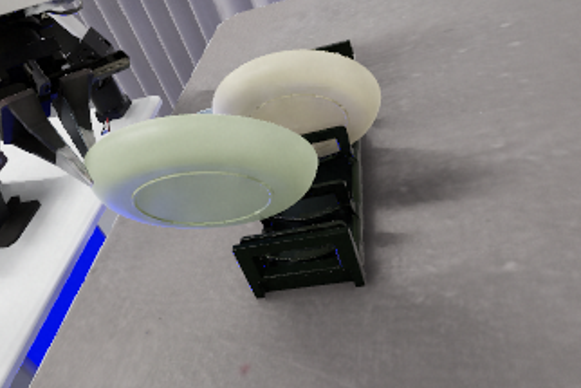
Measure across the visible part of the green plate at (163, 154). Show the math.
Real size ~ 17.5 cm
Opposite edges: (88, 171), (315, 171)
Apparent size = 315 - 88 = 227 px
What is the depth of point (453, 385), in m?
0.405
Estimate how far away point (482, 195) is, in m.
0.543
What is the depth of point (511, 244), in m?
0.485
